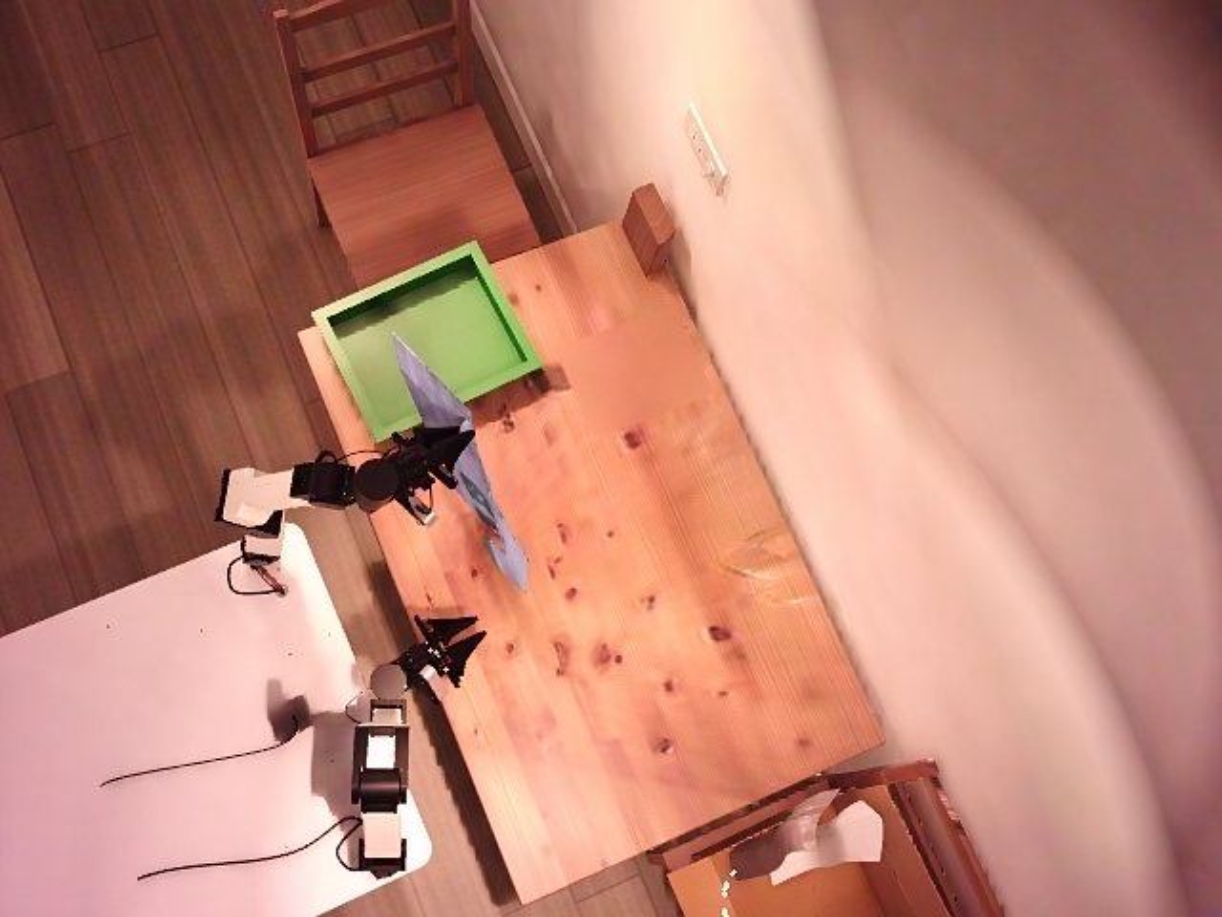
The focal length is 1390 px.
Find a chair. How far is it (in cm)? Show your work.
Pixel: (443, 201)
Edge pixels: (303, 154), (484, 115)
Span in pixels = √((484 - 303)² + (154 - 115)²) = 185 px
True span ≈ 42.8 cm
Distance = focal length · true span / span in pixels = 1390 · 42.8 / 185 = 321.6 cm
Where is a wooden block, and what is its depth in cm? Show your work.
Pixel: (652, 216)
Edge pixels: (632, 192), (664, 260)
Span in pixels = √((664 - 632)² + (260 - 192)²) = 75 px
True span ≈ 15.7 cm
Distance = focal length · true span / span in pixels = 1390 · 15.7 / 75 = 291.0 cm
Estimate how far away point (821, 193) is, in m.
2.053
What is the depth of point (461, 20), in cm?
295.5
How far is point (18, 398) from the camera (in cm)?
339.5
